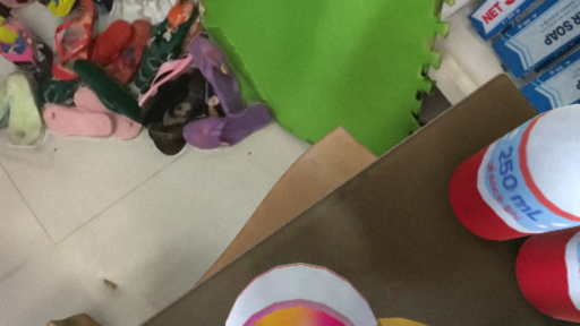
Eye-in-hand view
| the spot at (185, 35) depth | 123.9 centimeters |
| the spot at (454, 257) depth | 25.4 centimeters |
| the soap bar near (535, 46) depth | 70.1 centimeters |
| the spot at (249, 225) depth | 46.2 centimeters |
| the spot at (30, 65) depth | 122.8 centimeters |
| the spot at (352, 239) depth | 25.4 centimeters |
